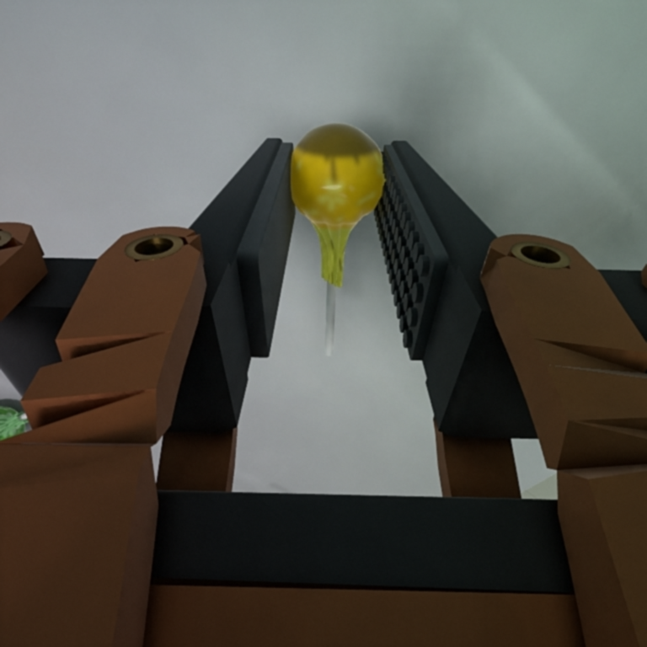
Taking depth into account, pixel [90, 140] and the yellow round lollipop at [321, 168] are 122mm apart.
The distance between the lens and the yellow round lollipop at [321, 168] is 88mm.
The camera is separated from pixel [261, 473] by 253mm.
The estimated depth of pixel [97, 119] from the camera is 149mm.
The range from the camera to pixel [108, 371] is 26mm.
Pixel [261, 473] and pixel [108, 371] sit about 249mm from each other.
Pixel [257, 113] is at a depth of 147mm.
